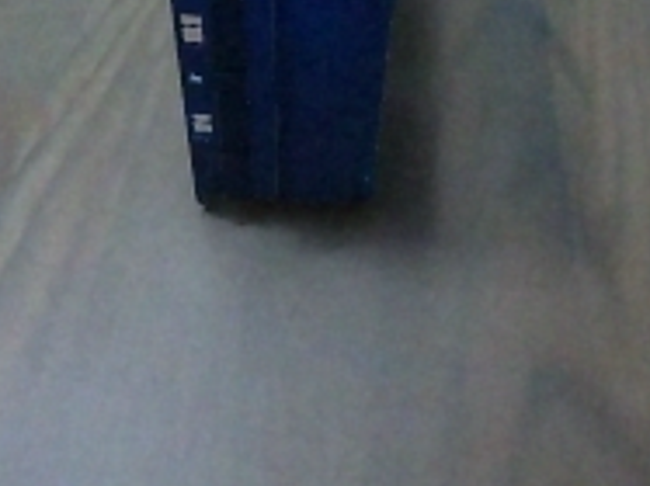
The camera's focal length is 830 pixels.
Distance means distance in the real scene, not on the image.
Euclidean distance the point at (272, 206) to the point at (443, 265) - 83 mm
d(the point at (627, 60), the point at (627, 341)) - 171 mm
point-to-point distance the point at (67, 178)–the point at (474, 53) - 226 mm
